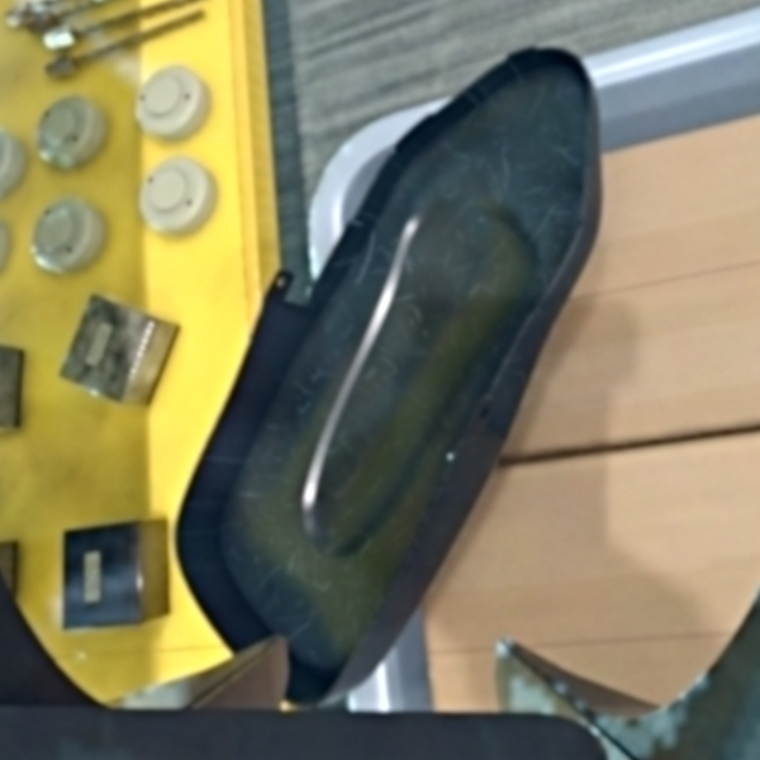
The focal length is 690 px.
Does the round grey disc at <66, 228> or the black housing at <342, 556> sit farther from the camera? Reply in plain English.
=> Of the round grey disc at <66, 228> and the black housing at <342, 556>, the more distant from the viewpoint is the round grey disc.
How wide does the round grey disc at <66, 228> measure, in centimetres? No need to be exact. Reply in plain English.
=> The breadth of the round grey disc at <66, 228> is about 9cm.
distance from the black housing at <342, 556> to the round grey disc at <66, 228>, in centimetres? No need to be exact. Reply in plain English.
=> The distance from the black housing at <342, 556> to the round grey disc at <66, 228> is 66cm.
